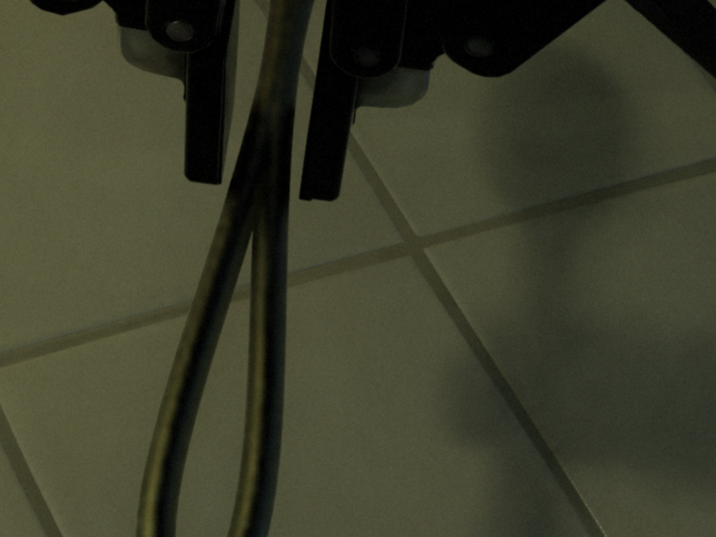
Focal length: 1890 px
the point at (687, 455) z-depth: 43.8 cm
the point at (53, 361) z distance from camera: 41.7 cm
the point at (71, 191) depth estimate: 44.7 cm
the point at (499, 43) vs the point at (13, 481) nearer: The point at (499, 43)
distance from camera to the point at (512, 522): 41.6 cm
